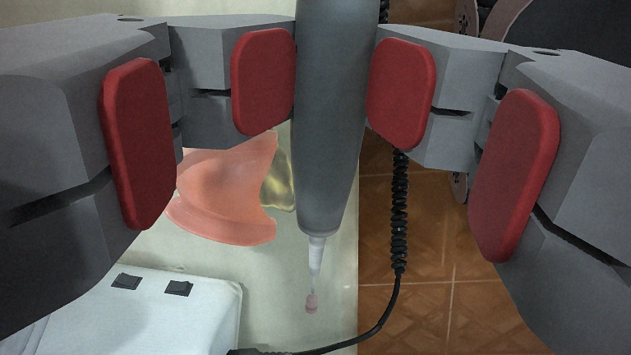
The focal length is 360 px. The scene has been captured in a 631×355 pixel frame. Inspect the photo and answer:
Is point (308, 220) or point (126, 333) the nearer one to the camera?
point (308, 220)

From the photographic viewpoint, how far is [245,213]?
0.548 feet

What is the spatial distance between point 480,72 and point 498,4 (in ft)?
2.026

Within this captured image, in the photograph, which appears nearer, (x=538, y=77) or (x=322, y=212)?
(x=538, y=77)

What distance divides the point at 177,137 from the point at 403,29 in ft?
0.258

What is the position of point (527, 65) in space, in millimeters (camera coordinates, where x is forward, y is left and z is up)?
(70, -41, 22)

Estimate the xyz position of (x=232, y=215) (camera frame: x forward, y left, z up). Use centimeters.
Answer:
(16.6, 3.8, -1.7)

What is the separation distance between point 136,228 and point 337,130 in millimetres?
78

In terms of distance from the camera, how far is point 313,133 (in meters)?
0.130

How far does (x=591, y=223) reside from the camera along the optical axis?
0.162 feet

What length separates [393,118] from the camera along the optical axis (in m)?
0.114

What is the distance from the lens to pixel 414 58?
101 mm

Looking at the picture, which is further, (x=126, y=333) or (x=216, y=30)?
(x=126, y=333)

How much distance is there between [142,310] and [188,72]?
0.572 feet

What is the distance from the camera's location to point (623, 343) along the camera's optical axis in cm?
4.9

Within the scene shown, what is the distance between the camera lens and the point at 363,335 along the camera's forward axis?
26.1 cm

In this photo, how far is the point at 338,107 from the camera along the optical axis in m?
0.124
